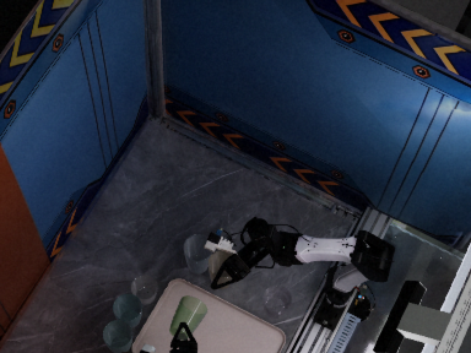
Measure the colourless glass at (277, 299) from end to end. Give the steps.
Physical size ≈ 9.3 cm
Edge pixels: (277, 285), (277, 318)
Apparent size = 318 - 285 = 33 px
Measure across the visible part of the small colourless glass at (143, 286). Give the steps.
Physical size ≈ 8.2 cm
Edge pixels: (135, 278), (155, 297)
Apparent size = √((155 - 135)² + (297 - 278)²) = 28 px
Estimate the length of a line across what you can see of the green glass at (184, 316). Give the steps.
Physical size ≈ 6.8 cm
Edge pixels: (175, 313), (199, 323)
Apparent size = √((199 - 175)² + (323 - 313)²) = 26 px
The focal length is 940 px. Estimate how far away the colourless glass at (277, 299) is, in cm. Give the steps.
Depth = focal length × physical size / apparent size = 940 × 9.3 / 33 = 264.9 cm
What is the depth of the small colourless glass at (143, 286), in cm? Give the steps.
Depth = focal length × physical size / apparent size = 940 × 8.2 / 28 = 275.3 cm
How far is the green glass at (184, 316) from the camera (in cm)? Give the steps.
Depth = focal length × physical size / apparent size = 940 × 6.8 / 26 = 245.8 cm
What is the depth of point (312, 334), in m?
2.747
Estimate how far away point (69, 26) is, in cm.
212.2
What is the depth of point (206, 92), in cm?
276.3
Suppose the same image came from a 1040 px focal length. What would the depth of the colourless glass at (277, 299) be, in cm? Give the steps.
Depth = focal length × physical size / apparent size = 1040 × 9.3 / 33 = 293.1 cm
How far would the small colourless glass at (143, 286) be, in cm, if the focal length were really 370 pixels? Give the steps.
Depth = focal length × physical size / apparent size = 370 × 8.2 / 28 = 108.4 cm
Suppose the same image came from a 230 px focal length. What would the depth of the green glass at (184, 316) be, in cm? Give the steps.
Depth = focal length × physical size / apparent size = 230 × 6.8 / 26 = 60.2 cm
